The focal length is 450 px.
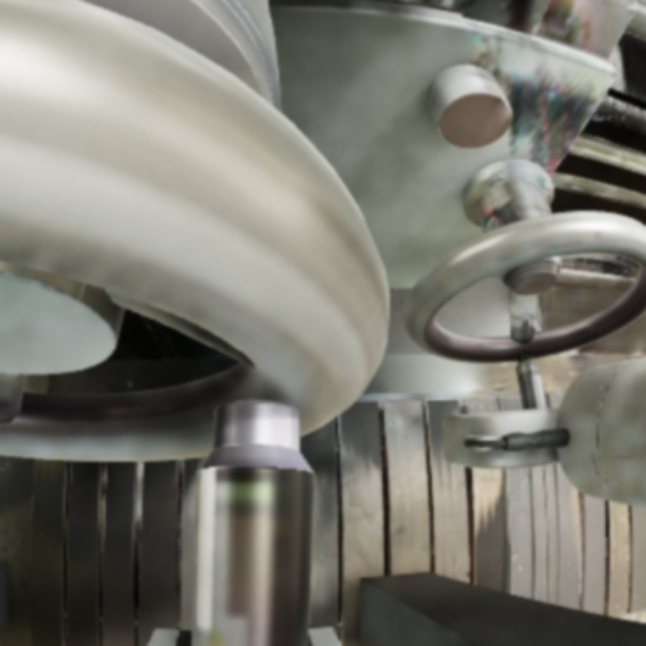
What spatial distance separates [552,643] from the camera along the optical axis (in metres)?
0.277

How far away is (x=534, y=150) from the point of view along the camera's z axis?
0.306 meters

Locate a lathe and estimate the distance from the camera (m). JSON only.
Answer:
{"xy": [55, 53], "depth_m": 0.016}

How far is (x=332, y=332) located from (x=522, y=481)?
1020 mm

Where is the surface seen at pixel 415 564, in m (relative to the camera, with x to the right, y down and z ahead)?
(0.198, 0.464, 0.795)

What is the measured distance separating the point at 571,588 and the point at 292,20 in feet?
3.663

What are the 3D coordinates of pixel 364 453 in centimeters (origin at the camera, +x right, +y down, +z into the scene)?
(8.6, 25.7, 87.7)

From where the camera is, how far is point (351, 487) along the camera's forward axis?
2.775 feet

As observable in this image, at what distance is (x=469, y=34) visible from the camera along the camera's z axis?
0.219 m

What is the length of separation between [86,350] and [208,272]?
0.054 meters

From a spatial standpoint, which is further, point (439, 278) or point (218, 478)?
point (439, 278)

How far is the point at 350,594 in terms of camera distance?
758 millimetres

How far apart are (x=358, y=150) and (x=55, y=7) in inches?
12.28

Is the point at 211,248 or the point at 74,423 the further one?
the point at 74,423

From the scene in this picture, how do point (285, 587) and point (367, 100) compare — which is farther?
point (367, 100)

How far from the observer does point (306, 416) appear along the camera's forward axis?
0.063 m

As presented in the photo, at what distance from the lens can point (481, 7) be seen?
0.135 meters

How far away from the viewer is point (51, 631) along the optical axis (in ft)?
2.098
